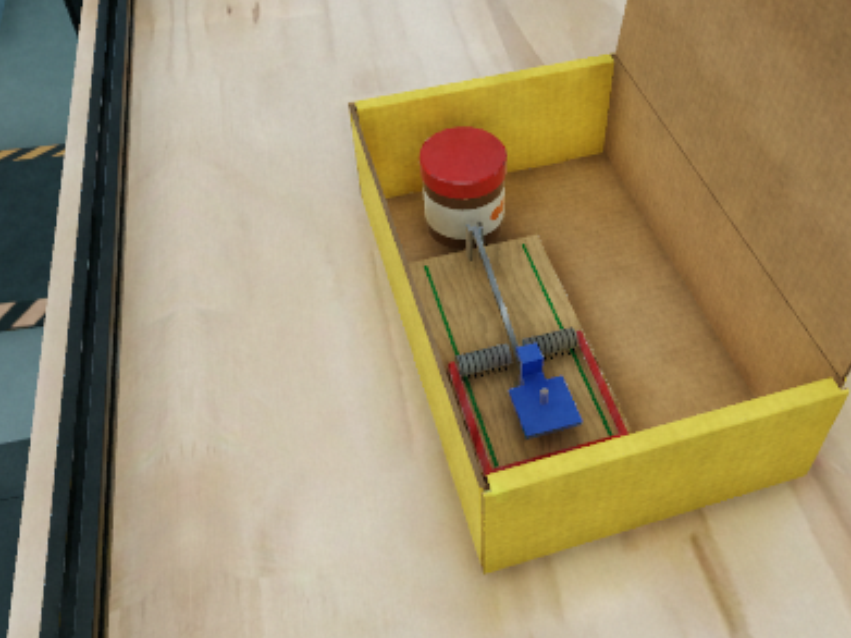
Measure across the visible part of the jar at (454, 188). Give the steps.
Actual span: about 4.3 cm
Edges: (422, 188), (504, 188)
Apparent span = 504 - 422 = 82 px
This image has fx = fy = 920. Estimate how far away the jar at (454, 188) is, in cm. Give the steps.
Distance from the camera = focal length * actual span / apparent span = 920 * 4.3 / 82 = 48.2 cm
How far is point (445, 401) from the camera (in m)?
0.378
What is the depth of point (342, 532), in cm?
40.0
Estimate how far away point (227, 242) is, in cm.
51.6
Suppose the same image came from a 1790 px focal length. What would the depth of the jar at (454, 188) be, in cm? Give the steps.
Distance from the camera = focal length * actual span / apparent span = 1790 * 4.3 / 82 = 93.9 cm
